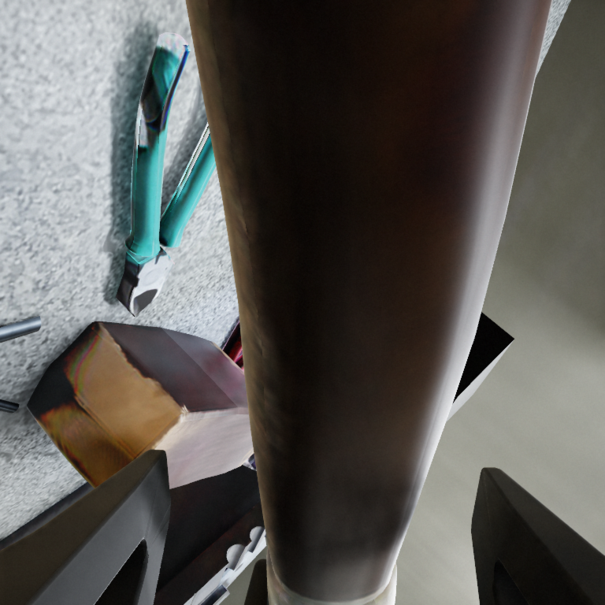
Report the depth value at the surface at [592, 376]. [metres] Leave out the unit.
1.486
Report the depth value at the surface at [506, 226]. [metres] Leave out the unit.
1.415
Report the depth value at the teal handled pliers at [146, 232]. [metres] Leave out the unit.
0.317
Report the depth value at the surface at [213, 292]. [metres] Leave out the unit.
0.451
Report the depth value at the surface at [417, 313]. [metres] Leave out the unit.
0.062
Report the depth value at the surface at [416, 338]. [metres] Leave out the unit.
0.065
